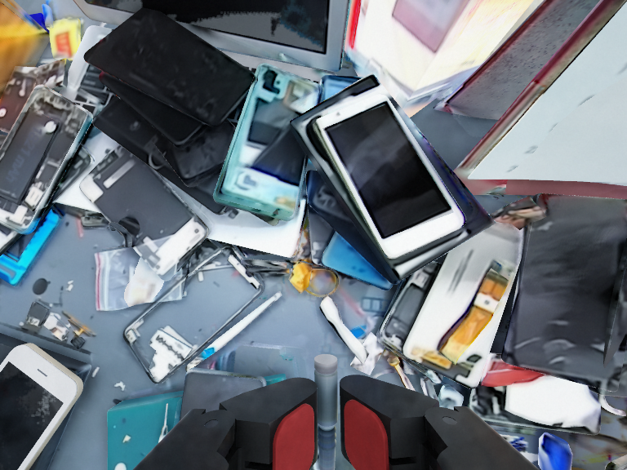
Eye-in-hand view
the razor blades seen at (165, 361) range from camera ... 23cm
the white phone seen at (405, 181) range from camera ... 20cm
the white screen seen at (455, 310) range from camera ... 22cm
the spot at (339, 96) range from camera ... 23cm
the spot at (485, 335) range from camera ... 21cm
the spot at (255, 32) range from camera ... 24cm
